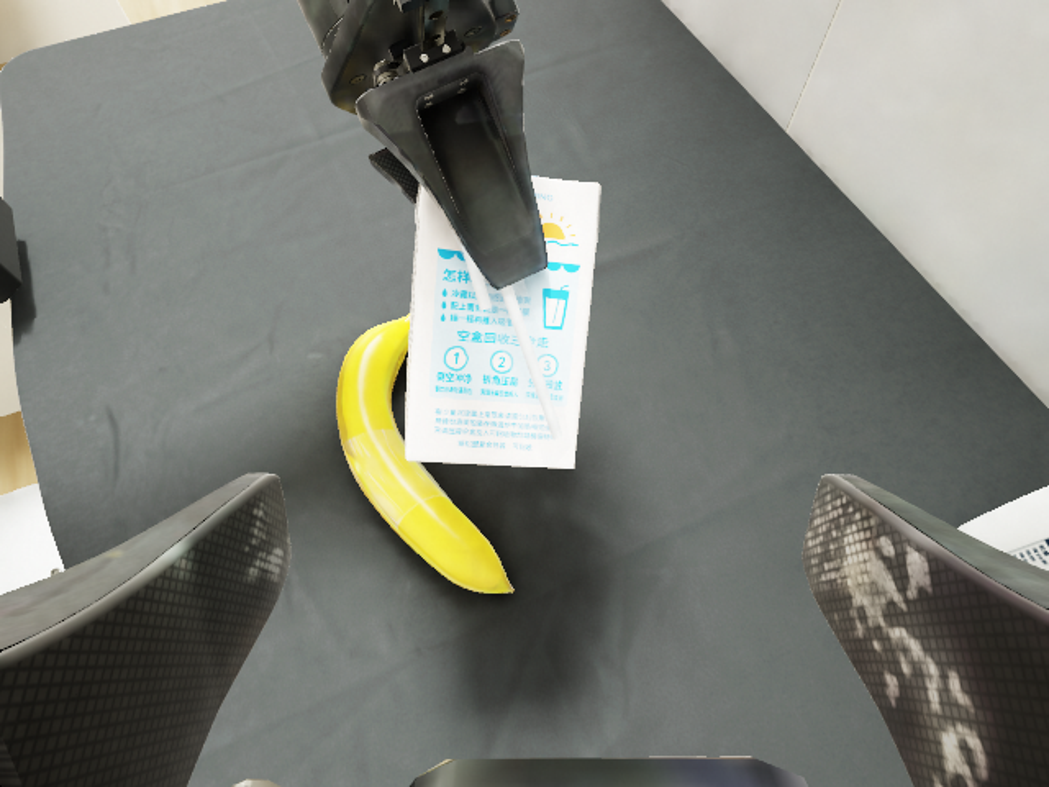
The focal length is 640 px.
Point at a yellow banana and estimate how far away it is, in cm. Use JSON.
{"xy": [423, 515], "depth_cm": 33.7}
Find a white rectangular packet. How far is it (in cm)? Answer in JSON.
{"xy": [481, 368], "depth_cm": 23.0}
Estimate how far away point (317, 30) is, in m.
0.22
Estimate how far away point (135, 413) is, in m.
0.41
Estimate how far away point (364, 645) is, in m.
0.34
